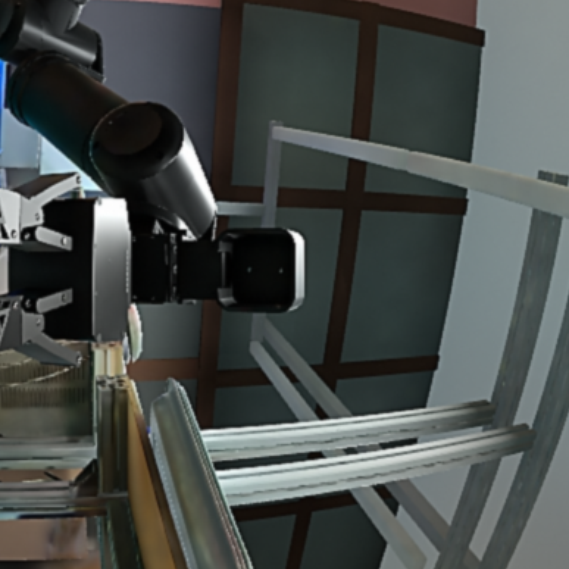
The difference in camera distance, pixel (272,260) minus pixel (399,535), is -83.9 centimeters.
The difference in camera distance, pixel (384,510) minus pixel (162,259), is 93.0 centimeters.
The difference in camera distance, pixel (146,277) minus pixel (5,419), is -39.9 centimeters.
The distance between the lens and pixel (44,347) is 25.9 centimeters.
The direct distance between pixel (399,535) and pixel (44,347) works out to 113.2 centimeters.
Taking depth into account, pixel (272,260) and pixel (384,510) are 109.6 centimeters apart.
